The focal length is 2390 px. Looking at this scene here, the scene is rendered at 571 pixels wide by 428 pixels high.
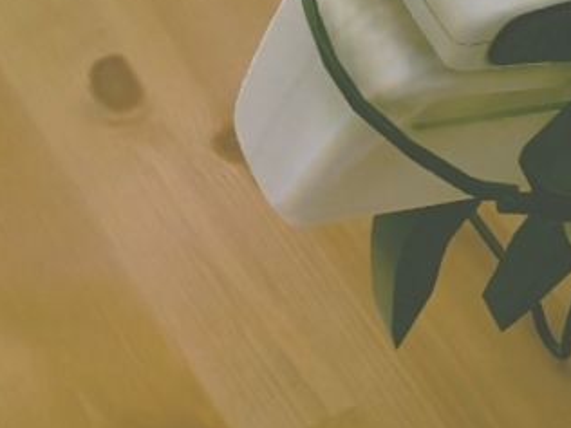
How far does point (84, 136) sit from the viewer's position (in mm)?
991

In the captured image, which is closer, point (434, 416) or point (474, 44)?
point (474, 44)

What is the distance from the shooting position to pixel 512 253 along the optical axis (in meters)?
0.745

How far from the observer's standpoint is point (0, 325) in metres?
0.936

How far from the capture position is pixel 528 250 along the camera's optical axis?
2.420 feet

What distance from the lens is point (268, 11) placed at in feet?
3.375

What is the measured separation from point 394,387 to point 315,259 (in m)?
0.068

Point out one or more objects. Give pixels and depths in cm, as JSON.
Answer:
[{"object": "black wire stand", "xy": [542, 331], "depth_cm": 92.2}]

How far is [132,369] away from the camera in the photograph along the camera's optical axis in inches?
36.32

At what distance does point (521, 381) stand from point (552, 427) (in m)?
0.023

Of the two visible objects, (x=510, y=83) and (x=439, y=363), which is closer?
(x=510, y=83)

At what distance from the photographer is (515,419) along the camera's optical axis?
35.61 inches

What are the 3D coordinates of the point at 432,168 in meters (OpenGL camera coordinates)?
(0.036, 0.011, -0.578)

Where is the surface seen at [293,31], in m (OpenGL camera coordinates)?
(0.002, 0.047, -0.609)

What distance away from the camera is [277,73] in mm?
616

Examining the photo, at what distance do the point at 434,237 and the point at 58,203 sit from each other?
0.315m

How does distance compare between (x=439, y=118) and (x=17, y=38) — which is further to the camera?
(x=17, y=38)

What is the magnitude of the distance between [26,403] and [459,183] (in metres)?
0.374
